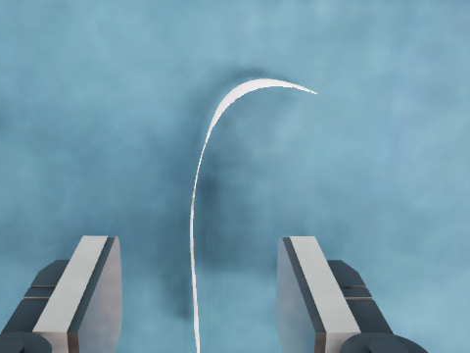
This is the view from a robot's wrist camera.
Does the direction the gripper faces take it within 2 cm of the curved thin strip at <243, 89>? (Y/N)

N

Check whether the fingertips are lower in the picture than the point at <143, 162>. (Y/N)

Y

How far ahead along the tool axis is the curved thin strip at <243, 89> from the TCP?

1.4 cm

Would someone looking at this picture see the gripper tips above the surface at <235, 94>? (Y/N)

N

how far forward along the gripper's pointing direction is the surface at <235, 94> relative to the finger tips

1.3 cm

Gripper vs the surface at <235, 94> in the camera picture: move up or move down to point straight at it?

up

